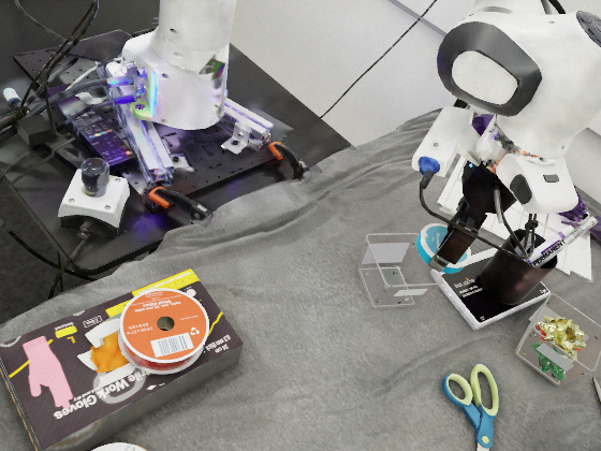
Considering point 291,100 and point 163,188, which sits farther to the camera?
point 291,100

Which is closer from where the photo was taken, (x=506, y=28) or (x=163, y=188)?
(x=506, y=28)

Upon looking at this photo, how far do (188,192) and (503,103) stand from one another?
0.515m

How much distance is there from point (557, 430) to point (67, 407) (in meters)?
0.654

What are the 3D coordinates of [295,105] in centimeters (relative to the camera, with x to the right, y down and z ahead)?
(-1.0, -25.7, 115.5)

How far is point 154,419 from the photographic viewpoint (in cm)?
63.9

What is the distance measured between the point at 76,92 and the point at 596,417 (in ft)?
3.115

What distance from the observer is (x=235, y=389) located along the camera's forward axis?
0.692 m

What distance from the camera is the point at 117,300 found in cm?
66.6

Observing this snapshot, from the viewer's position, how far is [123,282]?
2.467 ft

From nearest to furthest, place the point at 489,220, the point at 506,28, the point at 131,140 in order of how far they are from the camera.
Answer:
the point at 506,28 < the point at 131,140 < the point at 489,220

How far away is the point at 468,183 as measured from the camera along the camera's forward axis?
65.9cm

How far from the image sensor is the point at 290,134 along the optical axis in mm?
1081

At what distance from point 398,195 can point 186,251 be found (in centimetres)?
44.1

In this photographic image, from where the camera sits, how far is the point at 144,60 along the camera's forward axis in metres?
0.853

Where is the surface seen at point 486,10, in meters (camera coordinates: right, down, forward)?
(0.197, -0.228, 0.564)

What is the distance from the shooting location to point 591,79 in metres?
0.513
